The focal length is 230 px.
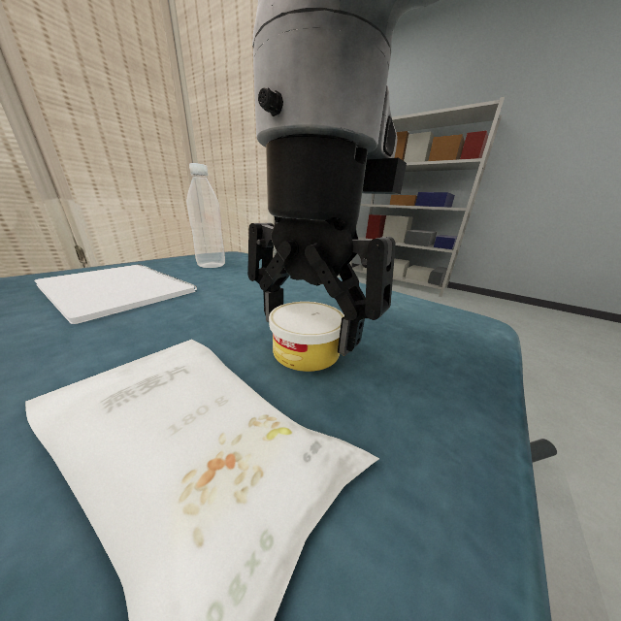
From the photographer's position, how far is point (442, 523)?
0.365ft

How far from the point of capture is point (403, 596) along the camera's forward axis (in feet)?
0.29

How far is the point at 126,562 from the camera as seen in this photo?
0.284 feet

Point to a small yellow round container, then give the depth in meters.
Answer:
(307, 361), 0.203 meters

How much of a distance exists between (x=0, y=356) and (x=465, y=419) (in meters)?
0.40

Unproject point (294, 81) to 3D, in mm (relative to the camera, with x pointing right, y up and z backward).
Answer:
(-9, 124, -122)

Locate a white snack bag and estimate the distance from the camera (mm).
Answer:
(167, 440), 123 mm

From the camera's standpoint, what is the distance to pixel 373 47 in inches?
4.75

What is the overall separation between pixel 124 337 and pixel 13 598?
0.658 ft

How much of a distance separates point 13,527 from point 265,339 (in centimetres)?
18.7

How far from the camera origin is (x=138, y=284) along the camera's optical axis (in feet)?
1.22

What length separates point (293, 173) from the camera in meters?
0.15

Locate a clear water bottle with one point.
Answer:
(209, 253)

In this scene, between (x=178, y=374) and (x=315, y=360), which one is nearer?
(x=178, y=374)

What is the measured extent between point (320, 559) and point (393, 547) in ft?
0.11

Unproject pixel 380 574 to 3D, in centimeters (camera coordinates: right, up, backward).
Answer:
(3.0, -11.1, -9.4)

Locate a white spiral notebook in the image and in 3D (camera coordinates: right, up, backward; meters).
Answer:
(81,293), at (-0.331, 0.025, -0.327)

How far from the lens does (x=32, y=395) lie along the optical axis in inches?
6.64

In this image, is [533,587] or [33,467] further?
[33,467]

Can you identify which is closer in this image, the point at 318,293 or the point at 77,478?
the point at 77,478

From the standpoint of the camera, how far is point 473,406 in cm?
18.1
